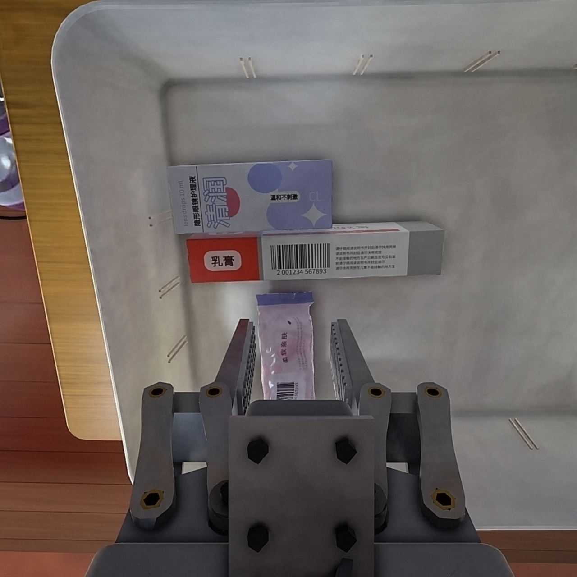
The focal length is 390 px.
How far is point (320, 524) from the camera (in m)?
0.072
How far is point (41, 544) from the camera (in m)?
1.193
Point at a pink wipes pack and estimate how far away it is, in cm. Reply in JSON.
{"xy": [296, 342], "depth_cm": 23.4}
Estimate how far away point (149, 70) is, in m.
0.195
